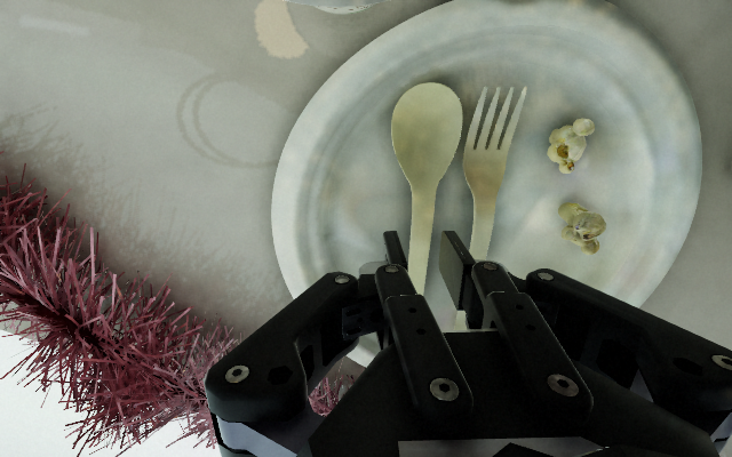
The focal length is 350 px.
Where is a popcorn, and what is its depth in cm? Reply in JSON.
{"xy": [559, 151], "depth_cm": 17.5}
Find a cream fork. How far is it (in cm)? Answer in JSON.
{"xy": [488, 169], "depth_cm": 18.6}
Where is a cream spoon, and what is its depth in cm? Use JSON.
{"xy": [428, 160], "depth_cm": 18.1}
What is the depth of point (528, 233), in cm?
20.5
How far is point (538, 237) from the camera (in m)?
0.206
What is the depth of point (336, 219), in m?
0.198
